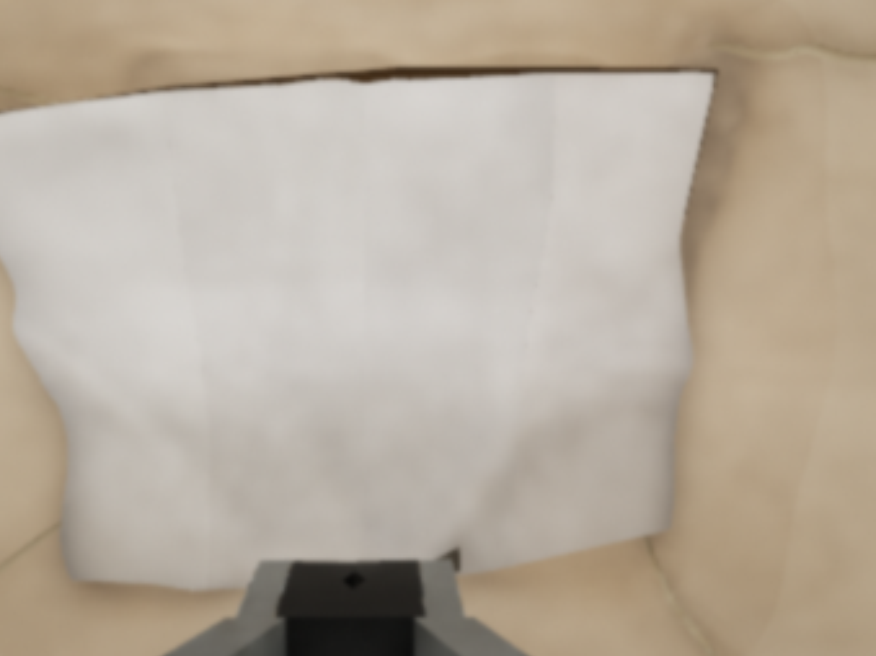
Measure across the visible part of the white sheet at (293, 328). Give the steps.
Real size ≈ 23.3 cm
Edges: (21, 345), (684, 306)
Size in the image = √((684 − 21)² + (345 − 306)²) = 664 px
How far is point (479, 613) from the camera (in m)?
0.229
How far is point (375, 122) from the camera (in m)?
0.202
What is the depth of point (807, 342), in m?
0.177
